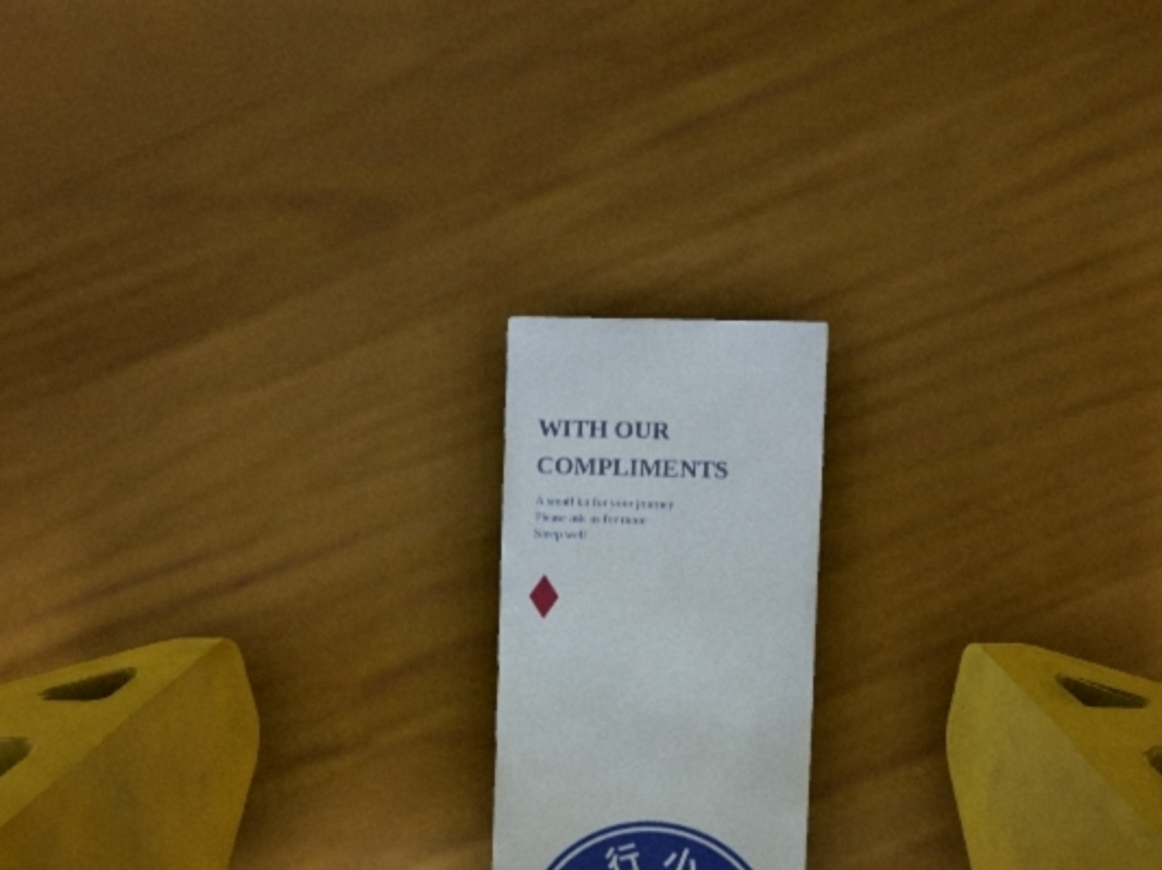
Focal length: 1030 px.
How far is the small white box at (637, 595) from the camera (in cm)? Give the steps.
Actual size ≈ 2.9 cm
Edge pixels: (499, 592), (817, 601)
Apparent size = √((817 - 499)² + (601 - 592)²) = 318 px
Depth = focal length · actual size / apparent size = 1030 · 2.9 / 318 = 9.4 cm
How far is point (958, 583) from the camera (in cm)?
10.8
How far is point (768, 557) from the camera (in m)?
0.093
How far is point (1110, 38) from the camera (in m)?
0.106
